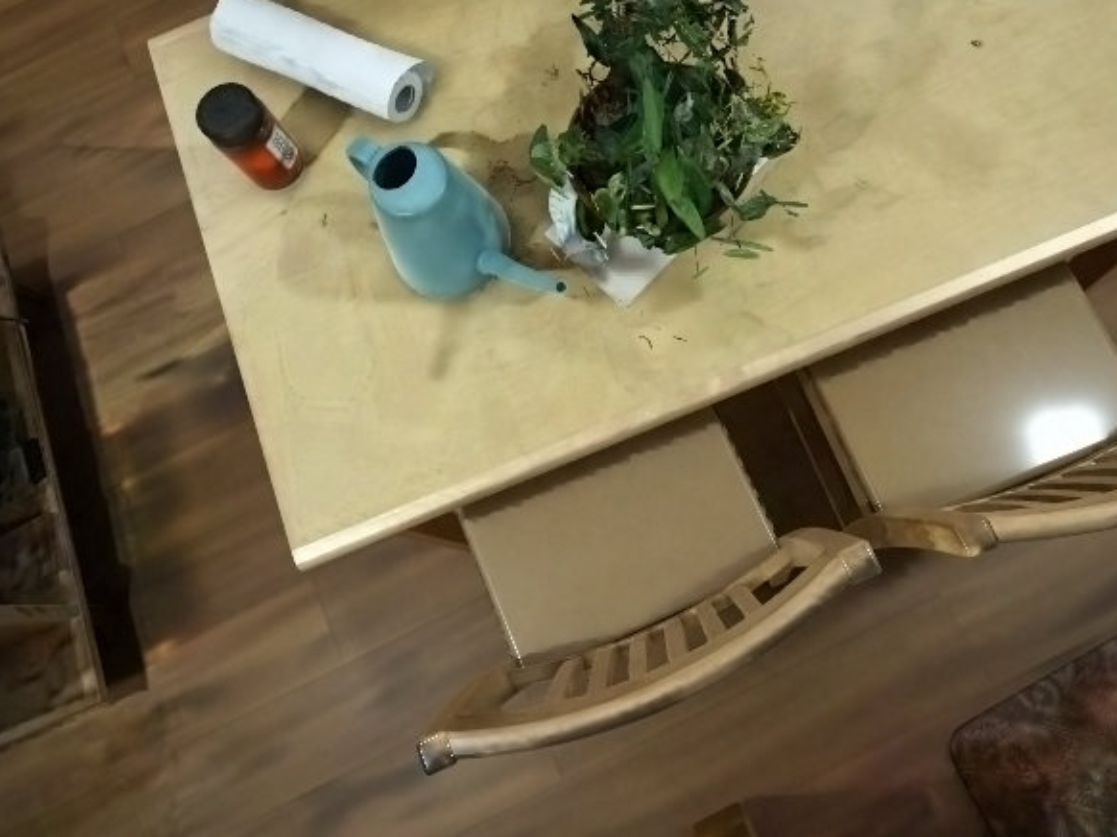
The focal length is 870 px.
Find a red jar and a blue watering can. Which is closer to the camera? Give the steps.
Red jar: pixel (275, 144), depth: about 102.7 cm
Blue watering can: pixel (434, 225), depth: about 90.0 cm
Compare the depths: 90.0 < 102.7
Closer: blue watering can
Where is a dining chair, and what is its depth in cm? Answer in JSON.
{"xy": [989, 359], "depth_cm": 123.9}
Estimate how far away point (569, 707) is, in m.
0.826
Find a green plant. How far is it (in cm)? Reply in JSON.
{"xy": [634, 173], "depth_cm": 86.4}
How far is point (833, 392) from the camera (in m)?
1.252
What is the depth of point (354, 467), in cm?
99.6
